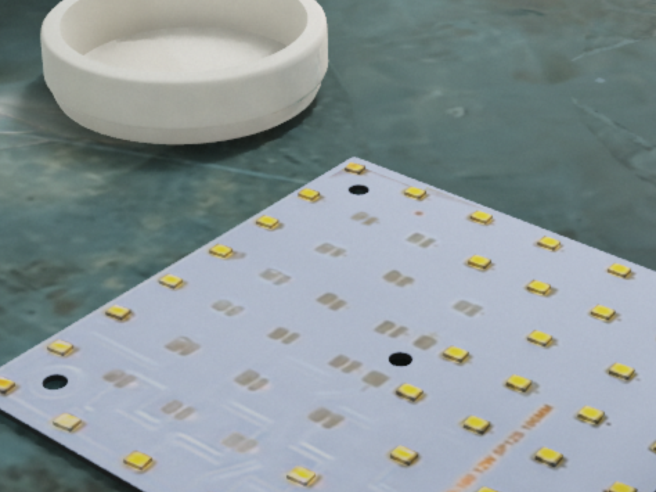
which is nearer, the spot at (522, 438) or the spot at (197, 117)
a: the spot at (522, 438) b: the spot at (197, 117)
a
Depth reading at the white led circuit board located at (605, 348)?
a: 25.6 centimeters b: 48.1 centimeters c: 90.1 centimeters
a
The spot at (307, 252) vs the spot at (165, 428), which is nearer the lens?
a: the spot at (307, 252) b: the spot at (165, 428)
b
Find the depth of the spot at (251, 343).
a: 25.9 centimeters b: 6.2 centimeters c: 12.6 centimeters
a
